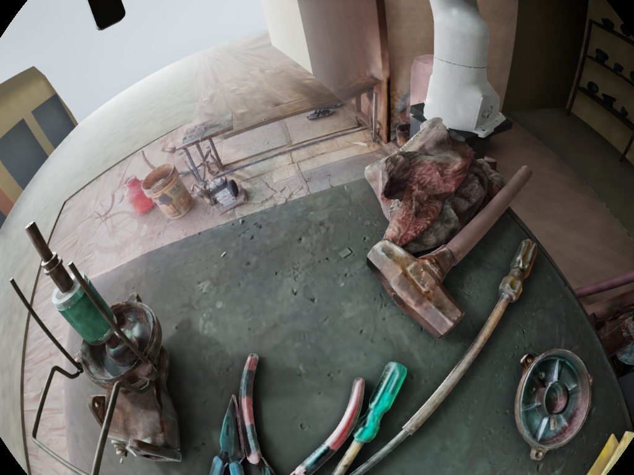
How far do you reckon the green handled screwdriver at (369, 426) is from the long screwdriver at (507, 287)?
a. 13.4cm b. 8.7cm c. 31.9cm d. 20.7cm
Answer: d.
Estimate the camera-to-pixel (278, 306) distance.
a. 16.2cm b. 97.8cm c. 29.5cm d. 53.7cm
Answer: c.
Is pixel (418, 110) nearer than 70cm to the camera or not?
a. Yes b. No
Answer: a.
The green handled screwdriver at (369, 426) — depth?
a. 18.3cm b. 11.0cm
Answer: a.
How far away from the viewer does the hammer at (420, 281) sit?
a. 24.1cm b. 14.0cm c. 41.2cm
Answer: a.
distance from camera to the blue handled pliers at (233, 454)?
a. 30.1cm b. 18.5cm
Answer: b.
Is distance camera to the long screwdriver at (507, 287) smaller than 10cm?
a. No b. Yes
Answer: a.
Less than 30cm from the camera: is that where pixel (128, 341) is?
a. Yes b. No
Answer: a.
